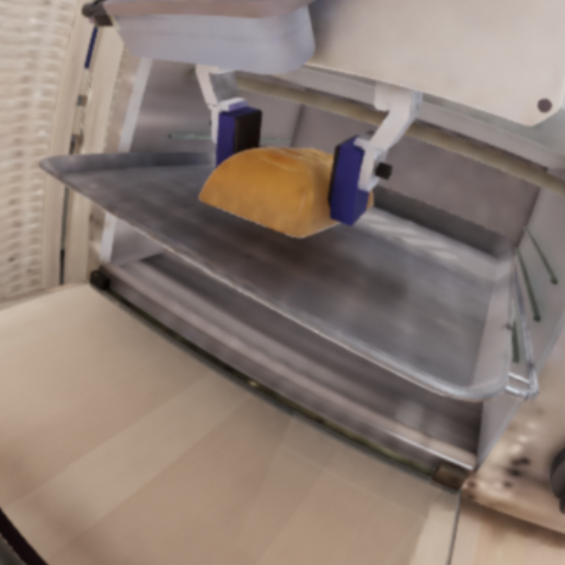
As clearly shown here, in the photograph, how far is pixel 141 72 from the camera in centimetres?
24.0

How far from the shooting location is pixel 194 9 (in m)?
0.102

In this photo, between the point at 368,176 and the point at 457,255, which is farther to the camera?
the point at 457,255

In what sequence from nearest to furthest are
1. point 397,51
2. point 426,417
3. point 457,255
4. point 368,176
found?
1. point 397,51
2. point 368,176
3. point 426,417
4. point 457,255

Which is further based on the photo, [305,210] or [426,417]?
[426,417]

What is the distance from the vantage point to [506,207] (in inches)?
14.63

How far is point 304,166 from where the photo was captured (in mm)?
162

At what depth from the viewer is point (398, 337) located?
0.446 ft

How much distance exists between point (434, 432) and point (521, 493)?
2.60 inches

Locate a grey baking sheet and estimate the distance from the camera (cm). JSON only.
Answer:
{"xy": [401, 253], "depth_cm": 22.5}

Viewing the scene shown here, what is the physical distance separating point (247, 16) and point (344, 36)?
38 mm

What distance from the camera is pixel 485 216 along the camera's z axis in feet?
1.265

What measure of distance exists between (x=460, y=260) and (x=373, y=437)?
12.6cm

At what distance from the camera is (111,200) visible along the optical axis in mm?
188

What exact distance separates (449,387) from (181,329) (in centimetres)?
18.9

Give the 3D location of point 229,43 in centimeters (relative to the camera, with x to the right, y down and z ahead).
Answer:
(-1.8, -7.6, 11.3)

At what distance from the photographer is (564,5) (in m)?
0.076

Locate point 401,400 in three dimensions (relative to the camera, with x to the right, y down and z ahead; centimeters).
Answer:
(7.5, 7.6, 24.2)
